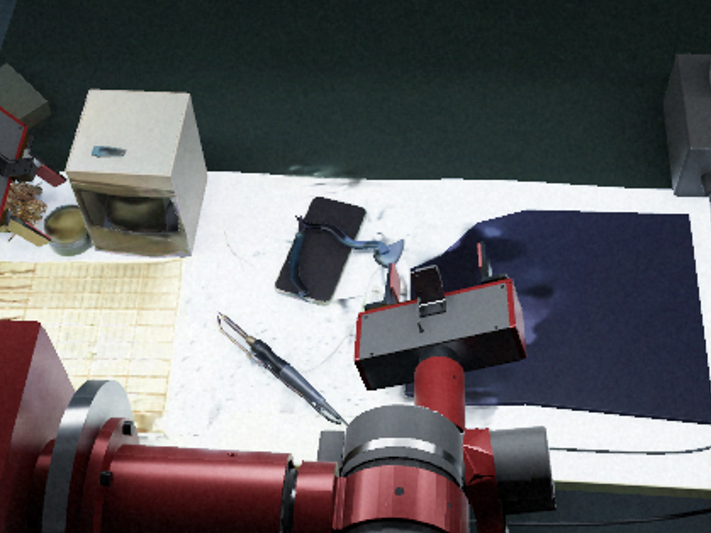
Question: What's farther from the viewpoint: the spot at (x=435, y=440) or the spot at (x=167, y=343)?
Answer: The farther one is the spot at (x=167, y=343).

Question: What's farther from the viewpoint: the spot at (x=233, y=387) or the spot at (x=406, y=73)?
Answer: The farther one is the spot at (x=406, y=73).

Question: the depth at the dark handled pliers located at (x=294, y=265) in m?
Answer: The camera is 1.50 m from the dark handled pliers located at (x=294, y=265).

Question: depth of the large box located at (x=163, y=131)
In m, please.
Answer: The large box located at (x=163, y=131) sits about 1.43 m away.

